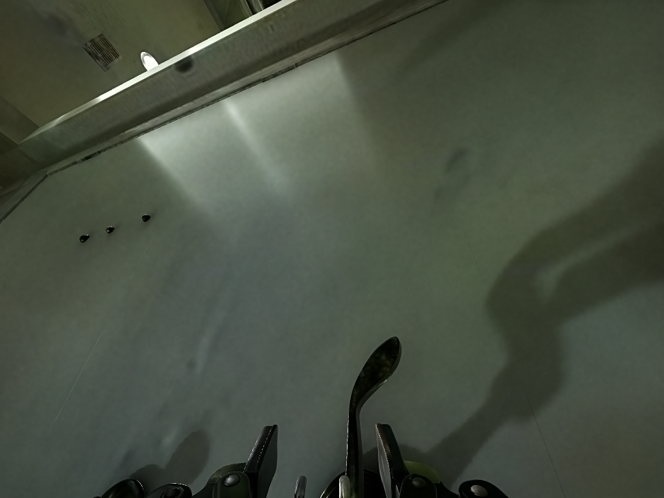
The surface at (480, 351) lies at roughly 200 mm from the camera.
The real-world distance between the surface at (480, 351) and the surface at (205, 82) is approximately 1011 mm.
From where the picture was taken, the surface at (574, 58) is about 352 mm away.
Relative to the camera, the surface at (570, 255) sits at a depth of 217 mm.
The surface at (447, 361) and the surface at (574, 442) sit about 75 mm from each other.
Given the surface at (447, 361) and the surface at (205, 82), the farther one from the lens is the surface at (205, 82).
